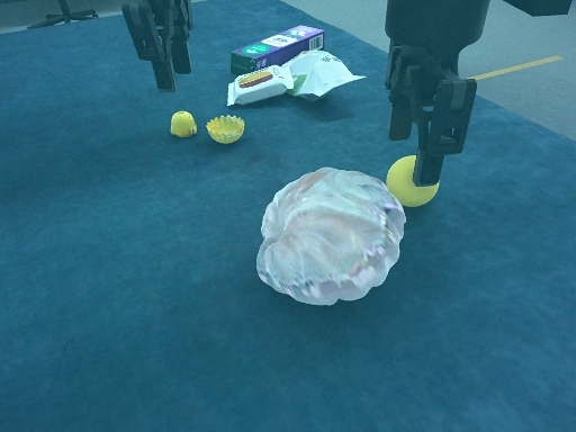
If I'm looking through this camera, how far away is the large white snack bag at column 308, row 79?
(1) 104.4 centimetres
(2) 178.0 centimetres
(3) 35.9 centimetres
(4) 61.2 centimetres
4
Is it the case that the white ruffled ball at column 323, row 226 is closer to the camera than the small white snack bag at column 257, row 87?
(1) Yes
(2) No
1
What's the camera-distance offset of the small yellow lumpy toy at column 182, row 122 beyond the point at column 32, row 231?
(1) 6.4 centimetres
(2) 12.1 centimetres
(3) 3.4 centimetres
2
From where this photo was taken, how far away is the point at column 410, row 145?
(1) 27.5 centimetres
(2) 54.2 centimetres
2
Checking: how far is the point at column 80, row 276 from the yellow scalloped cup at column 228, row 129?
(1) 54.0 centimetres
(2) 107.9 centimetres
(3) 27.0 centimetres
3
